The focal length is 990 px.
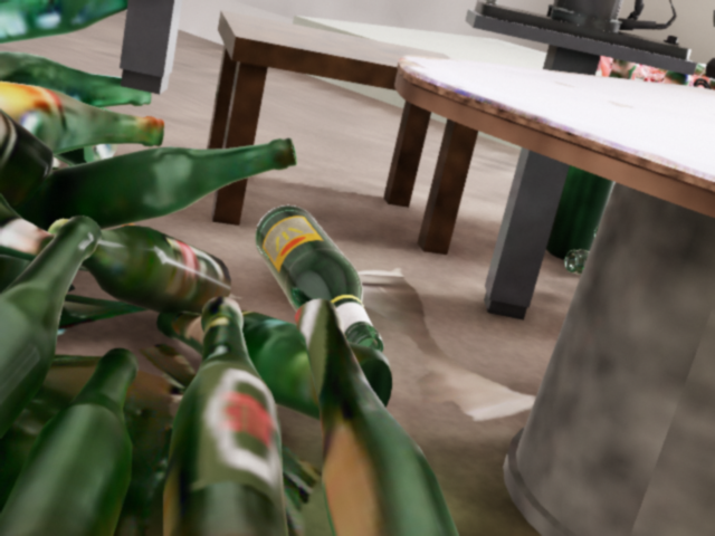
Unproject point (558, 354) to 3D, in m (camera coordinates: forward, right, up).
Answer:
(0.663, 0.134, -0.058)

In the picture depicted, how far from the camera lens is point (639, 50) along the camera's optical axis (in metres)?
0.909

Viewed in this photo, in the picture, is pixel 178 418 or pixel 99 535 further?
pixel 178 418

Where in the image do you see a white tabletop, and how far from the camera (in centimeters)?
[649, 127], 51.1 centimeters

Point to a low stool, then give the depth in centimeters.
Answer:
(230, 127), 107.4 centimeters

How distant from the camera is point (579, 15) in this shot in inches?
35.80

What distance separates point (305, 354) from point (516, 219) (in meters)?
0.383

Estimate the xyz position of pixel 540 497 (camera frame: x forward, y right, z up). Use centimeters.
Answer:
(64.7, 11.9, -15.0)

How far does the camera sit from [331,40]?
1185 millimetres

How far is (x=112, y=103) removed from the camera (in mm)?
962

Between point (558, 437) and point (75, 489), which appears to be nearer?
point (75, 489)

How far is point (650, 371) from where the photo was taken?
22.87 inches

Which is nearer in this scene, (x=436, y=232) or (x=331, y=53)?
(x=331, y=53)

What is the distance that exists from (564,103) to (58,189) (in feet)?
1.450

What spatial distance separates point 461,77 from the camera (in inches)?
21.48

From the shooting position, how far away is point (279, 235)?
0.943 meters

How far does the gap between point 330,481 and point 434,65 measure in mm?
247

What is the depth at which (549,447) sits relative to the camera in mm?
646

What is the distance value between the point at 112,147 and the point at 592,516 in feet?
1.983
